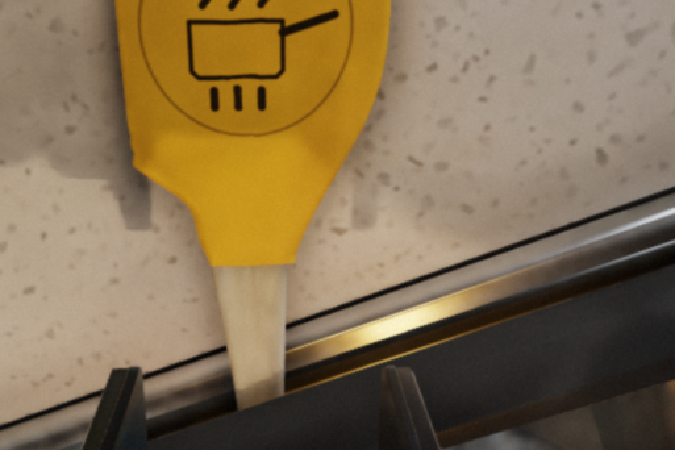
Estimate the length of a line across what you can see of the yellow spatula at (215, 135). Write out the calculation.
Actual size ≈ 5.8 cm
Edge pixels: (130, 144), (367, 120)
Size in pixels = √((367 - 130)² + (144 - 120)²) = 238 px
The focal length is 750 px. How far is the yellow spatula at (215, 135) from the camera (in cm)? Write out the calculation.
Distance from the camera = focal length · actual size / size in pixels = 750 · 5.8 / 238 = 18.3 cm
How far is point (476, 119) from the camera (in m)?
0.193
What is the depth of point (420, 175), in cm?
20.2
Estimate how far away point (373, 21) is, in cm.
17.3
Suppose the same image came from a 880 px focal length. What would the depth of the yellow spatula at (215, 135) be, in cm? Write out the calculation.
Distance from the camera = focal length · actual size / size in pixels = 880 · 5.8 / 238 = 21.4 cm
